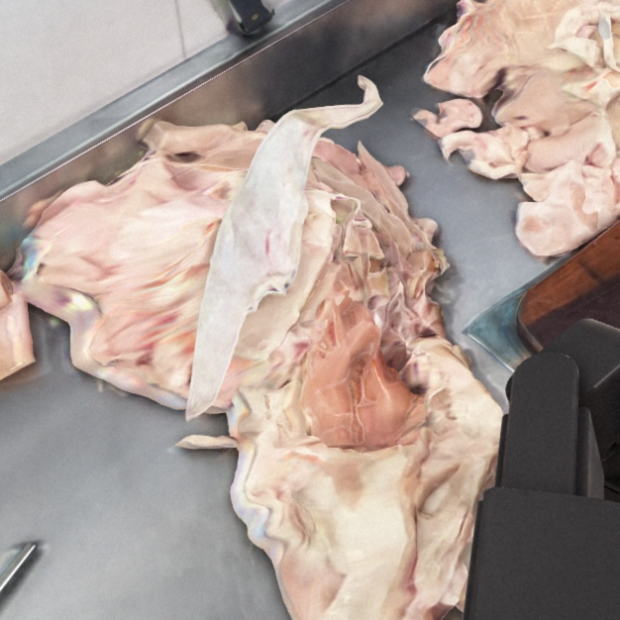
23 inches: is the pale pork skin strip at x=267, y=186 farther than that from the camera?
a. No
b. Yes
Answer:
b
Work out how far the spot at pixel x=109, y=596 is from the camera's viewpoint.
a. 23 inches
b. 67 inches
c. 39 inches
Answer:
c
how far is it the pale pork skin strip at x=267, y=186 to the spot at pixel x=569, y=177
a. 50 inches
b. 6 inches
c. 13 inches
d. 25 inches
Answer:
c
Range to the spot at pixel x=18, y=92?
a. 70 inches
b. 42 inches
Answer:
b
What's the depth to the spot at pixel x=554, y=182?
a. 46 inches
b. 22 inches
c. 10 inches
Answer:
a
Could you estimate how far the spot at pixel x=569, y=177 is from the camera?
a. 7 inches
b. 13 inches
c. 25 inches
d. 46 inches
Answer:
d
